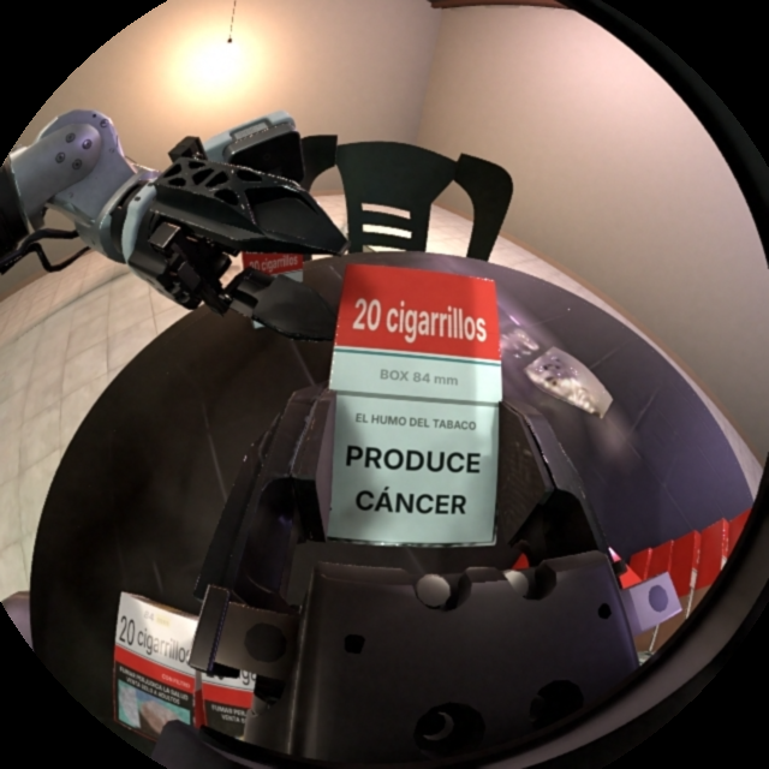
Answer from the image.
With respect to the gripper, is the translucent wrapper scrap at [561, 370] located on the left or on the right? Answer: right
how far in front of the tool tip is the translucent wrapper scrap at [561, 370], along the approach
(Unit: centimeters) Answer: 17.7
